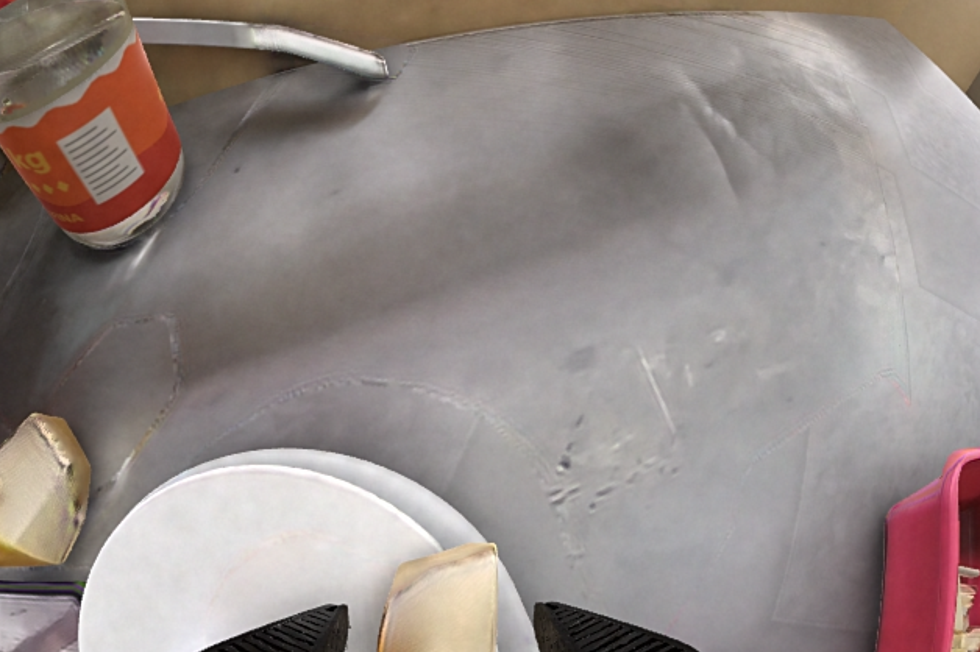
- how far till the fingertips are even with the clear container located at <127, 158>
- roughly 8.6 centimeters
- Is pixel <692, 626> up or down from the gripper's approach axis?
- down
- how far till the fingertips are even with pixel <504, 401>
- roughly 8.6 centimeters
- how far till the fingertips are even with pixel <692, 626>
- roughly 3.1 centimeters
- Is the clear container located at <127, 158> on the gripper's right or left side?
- left
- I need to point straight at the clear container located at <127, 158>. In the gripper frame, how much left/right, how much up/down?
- 15.6 centimeters to the left, 16.0 centimeters up
